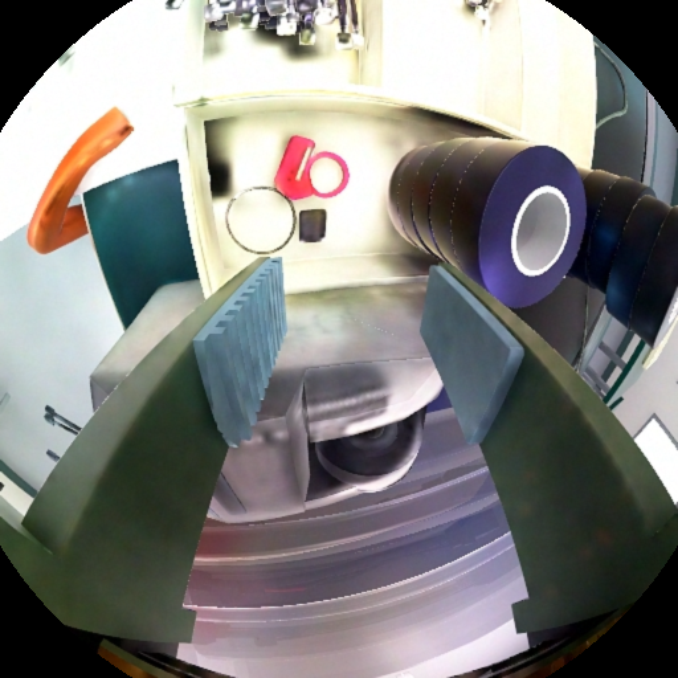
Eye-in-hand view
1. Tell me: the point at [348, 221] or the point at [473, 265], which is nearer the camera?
It's the point at [473, 265].
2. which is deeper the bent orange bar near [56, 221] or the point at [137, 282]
The point at [137, 282] is more distant.
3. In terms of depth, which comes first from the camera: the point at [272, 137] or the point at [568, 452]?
Pretty sure it's the point at [568, 452].
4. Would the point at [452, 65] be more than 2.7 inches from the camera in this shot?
yes
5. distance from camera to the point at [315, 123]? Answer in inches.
Maybe 5.0 inches.
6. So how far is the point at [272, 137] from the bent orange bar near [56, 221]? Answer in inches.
It's about 5.8 inches.
